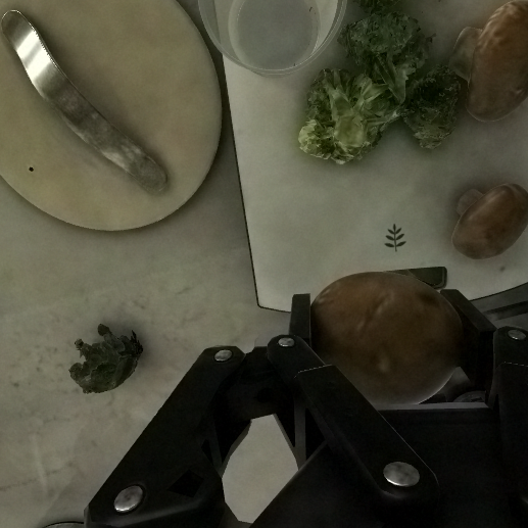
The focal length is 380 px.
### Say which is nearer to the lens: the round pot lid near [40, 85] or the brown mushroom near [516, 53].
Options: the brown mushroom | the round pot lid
the brown mushroom

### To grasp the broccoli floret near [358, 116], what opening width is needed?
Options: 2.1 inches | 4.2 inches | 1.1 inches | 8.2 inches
2.1 inches

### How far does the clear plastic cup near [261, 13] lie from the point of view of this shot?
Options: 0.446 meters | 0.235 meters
0.235 meters

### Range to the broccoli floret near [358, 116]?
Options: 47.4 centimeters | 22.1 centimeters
22.1 centimeters

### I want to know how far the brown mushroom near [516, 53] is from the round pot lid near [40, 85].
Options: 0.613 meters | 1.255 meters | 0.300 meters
0.300 meters

